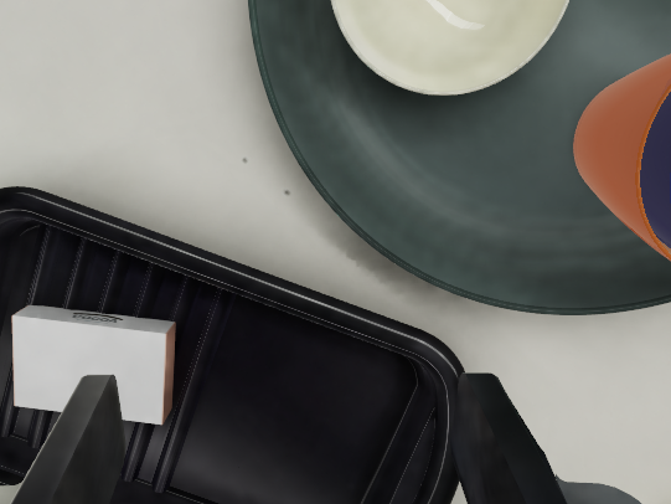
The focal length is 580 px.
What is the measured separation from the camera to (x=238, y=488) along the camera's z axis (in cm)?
29.5

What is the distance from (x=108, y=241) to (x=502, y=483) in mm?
195

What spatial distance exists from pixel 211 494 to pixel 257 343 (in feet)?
0.289

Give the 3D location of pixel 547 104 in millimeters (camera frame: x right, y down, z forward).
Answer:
(86, -60, 247)

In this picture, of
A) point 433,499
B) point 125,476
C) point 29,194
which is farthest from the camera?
point 125,476

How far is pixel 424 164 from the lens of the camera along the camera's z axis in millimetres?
252

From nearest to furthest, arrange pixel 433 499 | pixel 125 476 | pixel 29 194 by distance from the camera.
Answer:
pixel 29 194, pixel 433 499, pixel 125 476

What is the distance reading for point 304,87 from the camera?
0.238 m

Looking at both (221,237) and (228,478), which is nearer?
(221,237)

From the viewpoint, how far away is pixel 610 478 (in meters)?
0.295

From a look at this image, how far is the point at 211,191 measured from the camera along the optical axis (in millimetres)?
263

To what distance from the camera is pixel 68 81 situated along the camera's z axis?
0.824 ft

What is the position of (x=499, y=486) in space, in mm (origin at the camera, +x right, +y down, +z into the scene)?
(26, 37, 95)

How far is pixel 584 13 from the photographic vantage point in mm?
239

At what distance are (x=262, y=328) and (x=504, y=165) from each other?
5.13 inches

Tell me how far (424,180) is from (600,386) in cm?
13.1

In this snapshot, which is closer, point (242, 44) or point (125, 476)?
point (242, 44)

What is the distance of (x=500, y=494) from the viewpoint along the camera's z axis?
3.71 inches

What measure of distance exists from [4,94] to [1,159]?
1.15 inches

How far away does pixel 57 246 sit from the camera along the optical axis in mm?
265

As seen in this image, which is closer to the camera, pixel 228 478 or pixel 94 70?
pixel 94 70

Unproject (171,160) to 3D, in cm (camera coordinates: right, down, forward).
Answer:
(-7.4, -4.1, 25.9)

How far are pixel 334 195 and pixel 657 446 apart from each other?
20.2 centimetres
